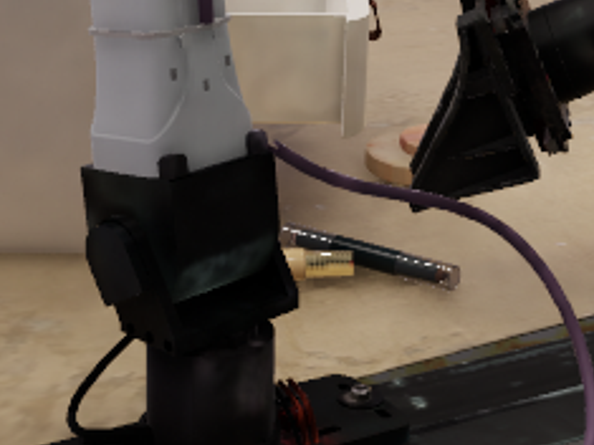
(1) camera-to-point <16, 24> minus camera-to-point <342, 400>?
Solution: approximately 7.2 inches
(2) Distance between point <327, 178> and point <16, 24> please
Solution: approximately 12.5 inches
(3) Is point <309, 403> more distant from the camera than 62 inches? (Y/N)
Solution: N
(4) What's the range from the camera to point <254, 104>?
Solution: approximately 47.7 inches
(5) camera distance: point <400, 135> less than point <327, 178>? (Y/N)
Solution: N
